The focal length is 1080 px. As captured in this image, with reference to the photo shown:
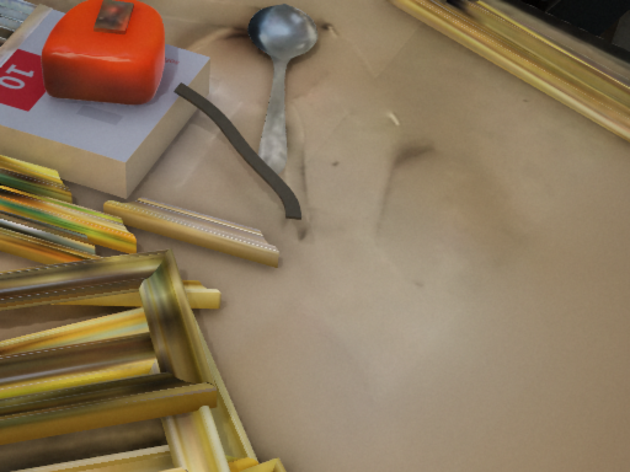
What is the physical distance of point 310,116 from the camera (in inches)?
29.29

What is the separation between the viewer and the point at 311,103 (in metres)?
0.753

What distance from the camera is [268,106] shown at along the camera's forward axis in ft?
2.423

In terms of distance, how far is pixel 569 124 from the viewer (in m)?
0.766

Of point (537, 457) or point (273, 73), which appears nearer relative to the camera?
point (537, 457)

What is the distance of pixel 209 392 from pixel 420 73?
35.6cm

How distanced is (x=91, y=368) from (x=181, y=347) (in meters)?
0.047

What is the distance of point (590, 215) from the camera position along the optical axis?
27.61 inches

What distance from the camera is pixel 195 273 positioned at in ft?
2.073

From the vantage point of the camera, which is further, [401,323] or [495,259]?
[495,259]

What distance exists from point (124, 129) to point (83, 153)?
31 millimetres

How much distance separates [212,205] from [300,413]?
162 millimetres

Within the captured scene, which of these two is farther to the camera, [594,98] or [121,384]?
[594,98]

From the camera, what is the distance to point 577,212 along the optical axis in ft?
2.305

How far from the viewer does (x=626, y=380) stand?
608mm

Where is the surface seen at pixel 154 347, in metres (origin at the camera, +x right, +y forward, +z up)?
(-0.082, 0.552, -0.057)

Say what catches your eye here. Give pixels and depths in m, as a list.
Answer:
- orange tape measure [116, 39]: 0.669 m
- long gold molding strip [470, 37]: 0.812 m
- steel spoon [281, 32]: 0.804 m

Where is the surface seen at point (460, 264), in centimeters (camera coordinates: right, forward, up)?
(8.9, 65.8, -1.8)
